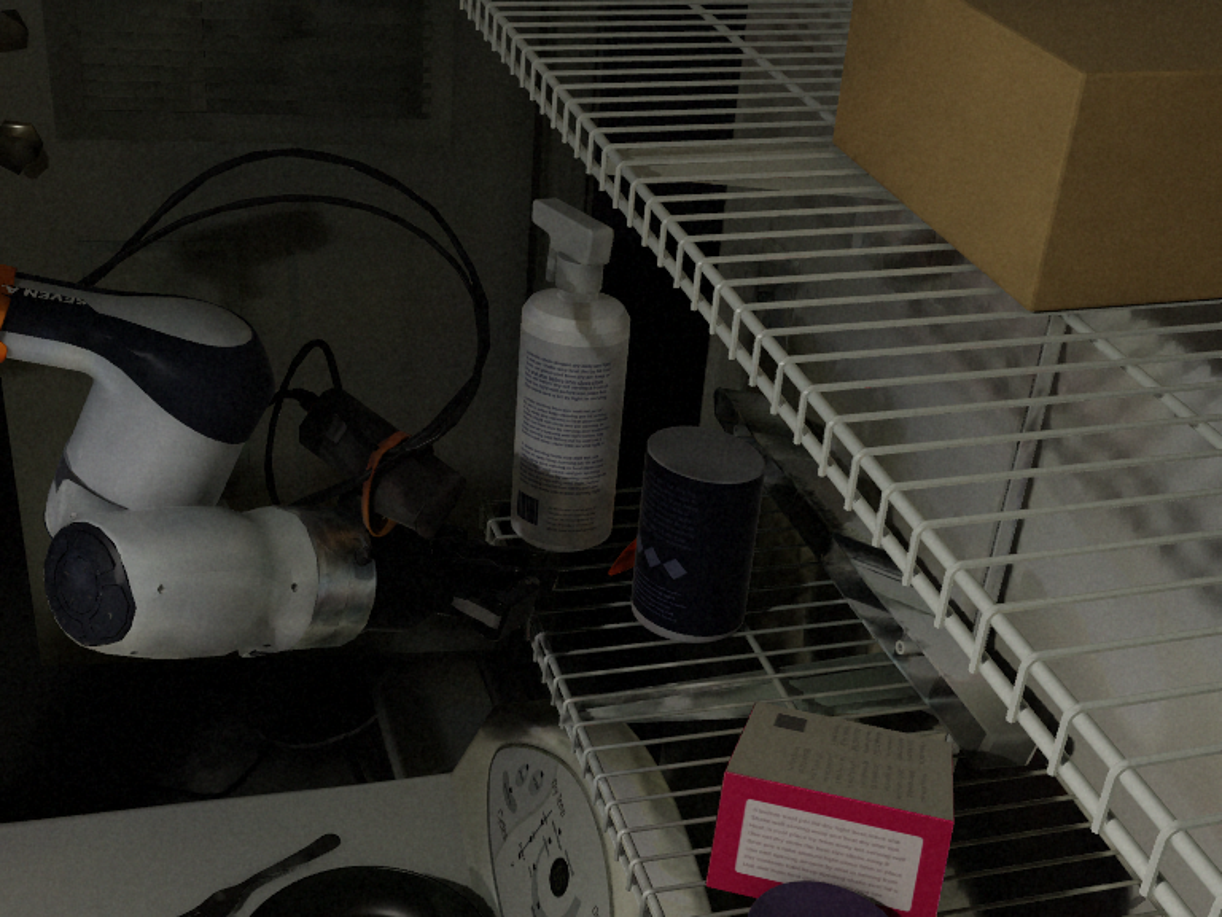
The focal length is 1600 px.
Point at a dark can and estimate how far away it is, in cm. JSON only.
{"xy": [700, 585], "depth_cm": 110.8}
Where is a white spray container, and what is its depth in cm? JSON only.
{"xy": [565, 424], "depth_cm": 116.0}
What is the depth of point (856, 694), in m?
1.151
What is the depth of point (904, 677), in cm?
115.7
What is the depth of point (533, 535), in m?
1.215
